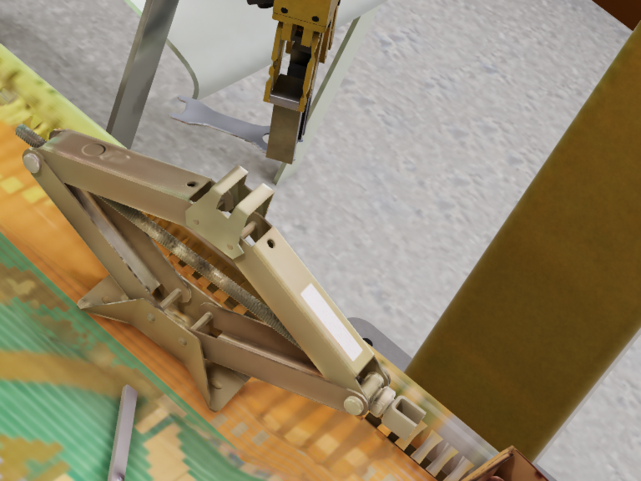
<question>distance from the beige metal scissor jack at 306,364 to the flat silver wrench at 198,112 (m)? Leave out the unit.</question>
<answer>0.22</answer>
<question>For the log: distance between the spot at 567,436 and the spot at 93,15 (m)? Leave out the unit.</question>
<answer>0.90</answer>
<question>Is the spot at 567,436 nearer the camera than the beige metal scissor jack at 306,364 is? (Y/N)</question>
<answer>N</answer>
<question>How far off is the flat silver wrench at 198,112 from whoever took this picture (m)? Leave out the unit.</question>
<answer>1.26</answer>
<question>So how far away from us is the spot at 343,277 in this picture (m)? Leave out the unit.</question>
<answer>2.10</answer>
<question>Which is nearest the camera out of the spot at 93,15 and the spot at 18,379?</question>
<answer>spot at 18,379</answer>
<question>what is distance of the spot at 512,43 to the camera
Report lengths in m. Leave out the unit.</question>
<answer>2.70</answer>
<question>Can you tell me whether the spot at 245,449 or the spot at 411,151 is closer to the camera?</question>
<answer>spot at 245,449</answer>
